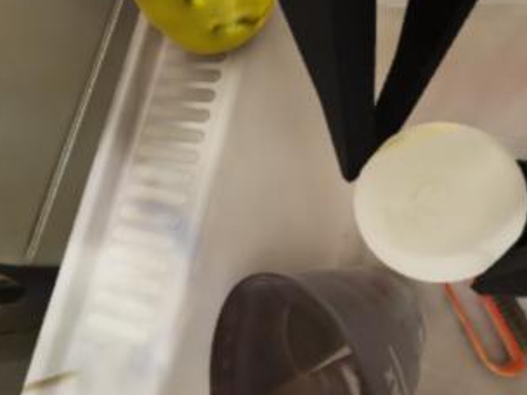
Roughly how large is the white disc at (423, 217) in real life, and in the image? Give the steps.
Physical size: about 4.2 cm
Edges: (381, 260), (499, 143)
Size in the image = sqrt((499 - 381)^2 + (260 - 143)^2) = 166 px
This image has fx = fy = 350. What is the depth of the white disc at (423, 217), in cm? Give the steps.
Depth = focal length * physical size / size in the image = 350 * 4.2 / 166 = 8.9 cm
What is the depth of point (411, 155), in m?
0.098
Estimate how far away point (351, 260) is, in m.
0.372
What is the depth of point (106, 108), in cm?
29.3
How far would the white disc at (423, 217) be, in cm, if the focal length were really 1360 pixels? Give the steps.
Depth = focal length * physical size / size in the image = 1360 * 4.2 / 166 = 34.4 cm
